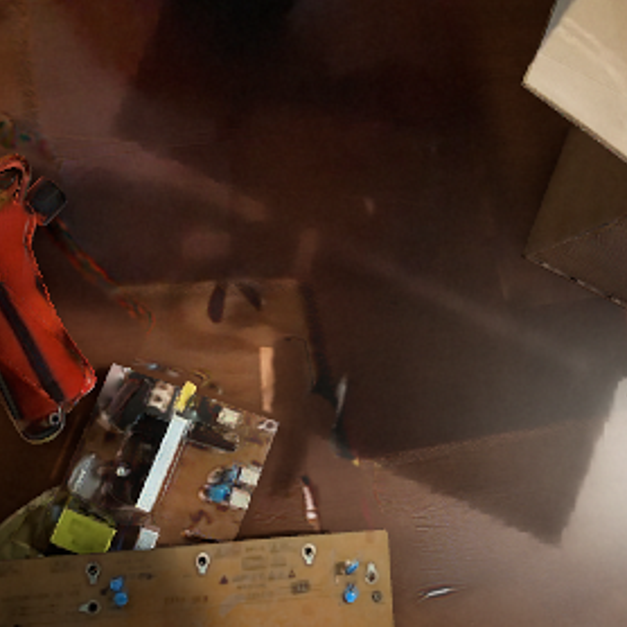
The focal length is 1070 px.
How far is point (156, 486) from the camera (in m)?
0.616
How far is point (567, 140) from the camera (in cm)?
74.8
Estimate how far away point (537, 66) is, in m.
0.518
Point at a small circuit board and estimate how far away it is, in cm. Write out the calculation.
Location: (208, 465)
Endpoints: (74, 452), (241, 523)
Size in the image = sqrt((241 - 74)^2 + (523 - 452)^2) = 181 px
Actual size: about 10.8 cm
Depth = focal length * actual size / size in the image = 1070 * 10.8 / 181 = 63.8 cm
